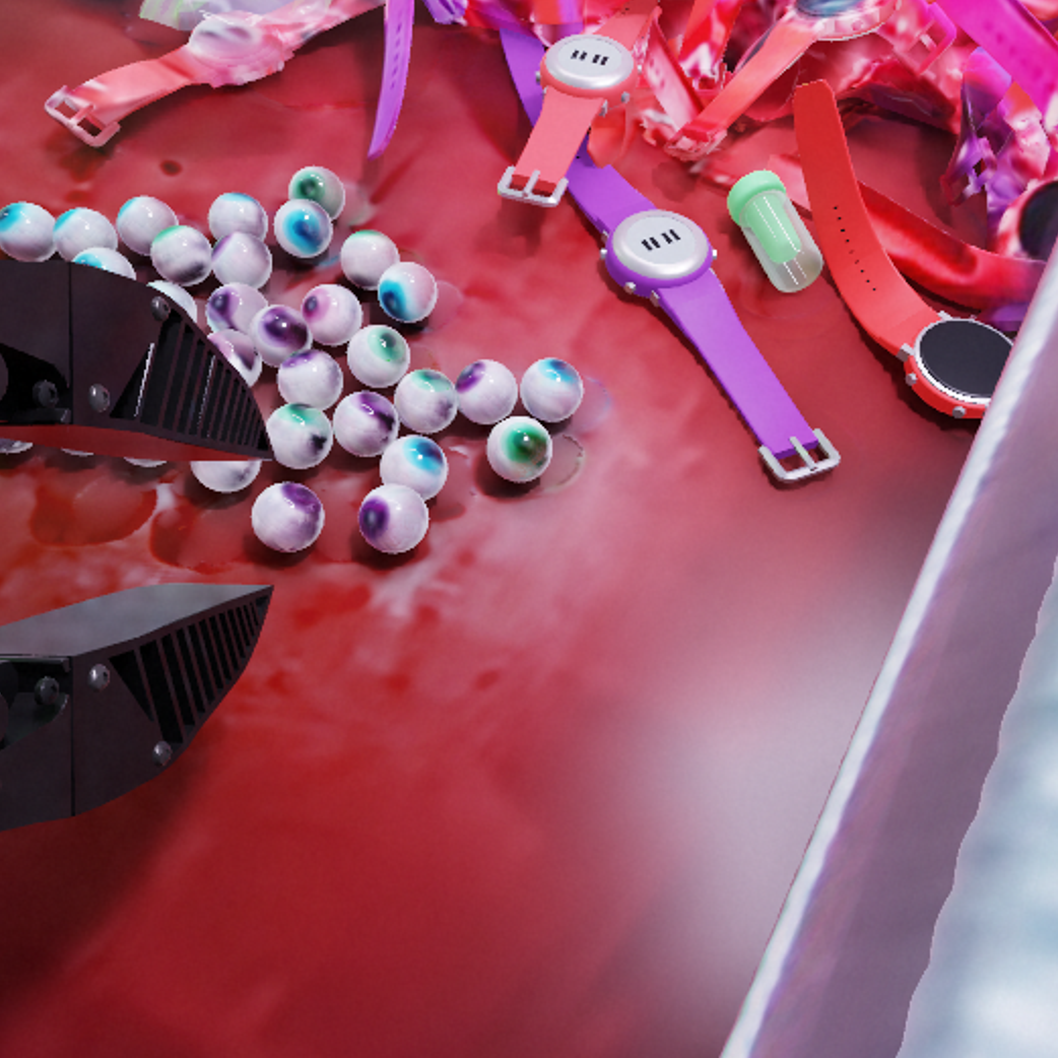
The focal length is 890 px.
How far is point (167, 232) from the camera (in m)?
0.28
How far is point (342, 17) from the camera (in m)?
0.35
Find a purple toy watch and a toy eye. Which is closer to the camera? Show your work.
Purple toy watch: at (654, 254), depth ≈ 29.0 cm
Toy eye: at (291, 510), depth ≈ 22.9 cm
Compare the depths: 22.9 < 29.0
Answer: toy eye
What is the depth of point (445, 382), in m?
0.25
